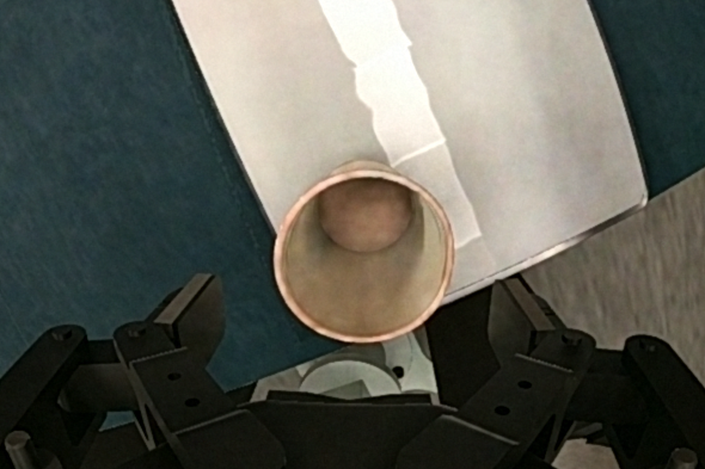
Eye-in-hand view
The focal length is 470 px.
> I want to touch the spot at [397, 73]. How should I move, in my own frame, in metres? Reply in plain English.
Measured from the fingertips in the gripper frame, the spot at [397, 73] lies 0.019 meters right, 0.076 meters up and 0.120 meters forward.
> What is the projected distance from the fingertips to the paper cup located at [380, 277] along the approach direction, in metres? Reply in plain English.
The paper cup located at [380, 277] lies ahead of the gripper tips, along the gripper axis, by 0.084 meters.
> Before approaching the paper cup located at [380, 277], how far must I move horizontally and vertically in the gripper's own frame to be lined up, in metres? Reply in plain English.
To line the gripper up with the paper cup located at [380, 277] in its own frame, it should move 0.010 meters right and 0.026 meters down.
